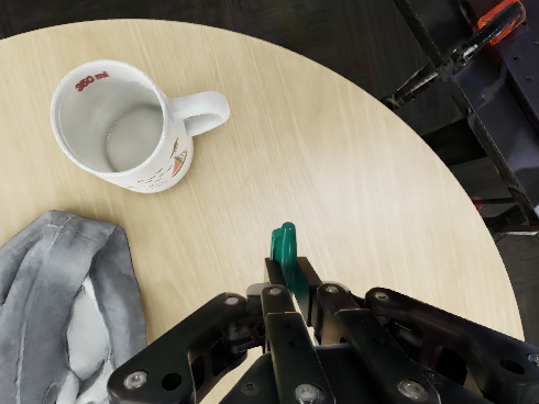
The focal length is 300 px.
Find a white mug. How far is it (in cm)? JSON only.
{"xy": [101, 101], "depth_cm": 28.3}
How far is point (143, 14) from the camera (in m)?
1.04
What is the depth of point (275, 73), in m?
0.33
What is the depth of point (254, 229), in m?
0.34
